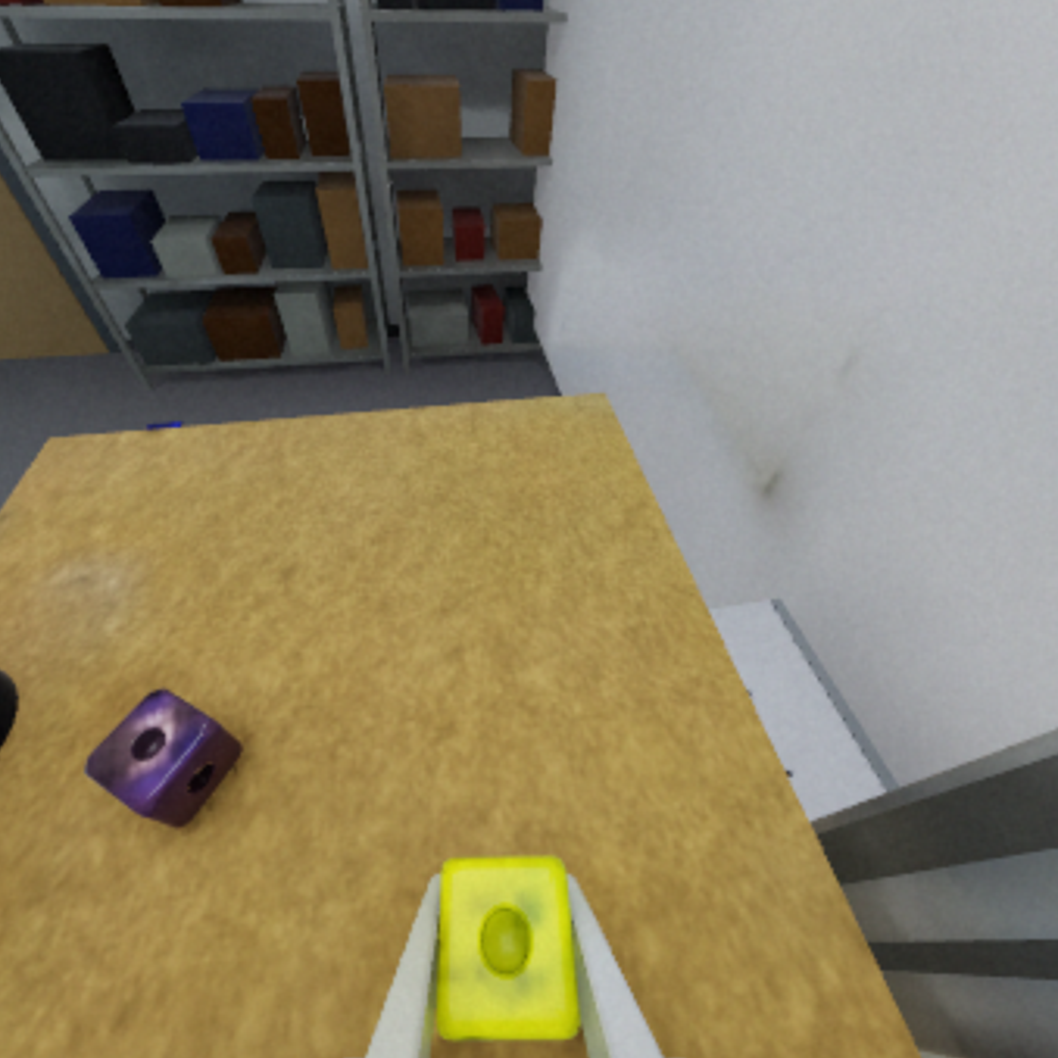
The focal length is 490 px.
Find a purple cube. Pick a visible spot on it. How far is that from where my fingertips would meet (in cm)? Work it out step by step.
Where the fingertips would meet: at (503, 904), depth ≈ 14.0 cm
Purple cube: at (142, 759), depth ≈ 18.6 cm
Forward = object depth − fingertip depth = 18.6 − 14.0 = 4.6 cm
Right of the fingertips ≈ -13.6 cm
Down from the fingertips ≈ -1.7 cm
Distance = √(forward² + right² + down²) = √(4.6² + (-13.6)² + (-1.7)²) = 14.5 cm
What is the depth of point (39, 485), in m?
0.322
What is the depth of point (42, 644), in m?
0.247
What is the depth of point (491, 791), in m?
0.205
